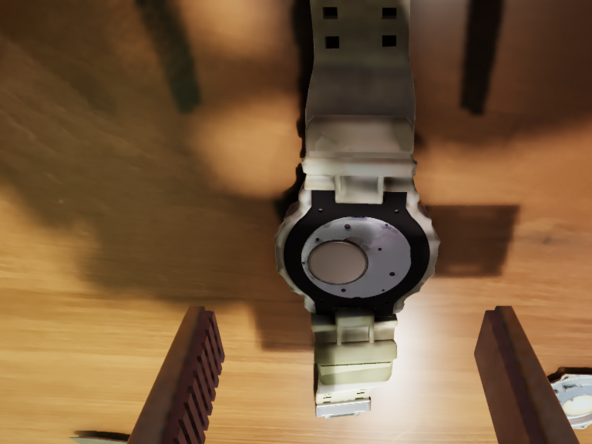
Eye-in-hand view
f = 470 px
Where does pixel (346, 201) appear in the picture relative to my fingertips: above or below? above
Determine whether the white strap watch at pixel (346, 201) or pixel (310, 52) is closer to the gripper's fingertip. white strap watch at pixel (346, 201)
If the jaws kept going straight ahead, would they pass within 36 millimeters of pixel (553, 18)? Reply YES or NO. NO
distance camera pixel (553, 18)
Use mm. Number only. 121
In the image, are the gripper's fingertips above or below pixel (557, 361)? above
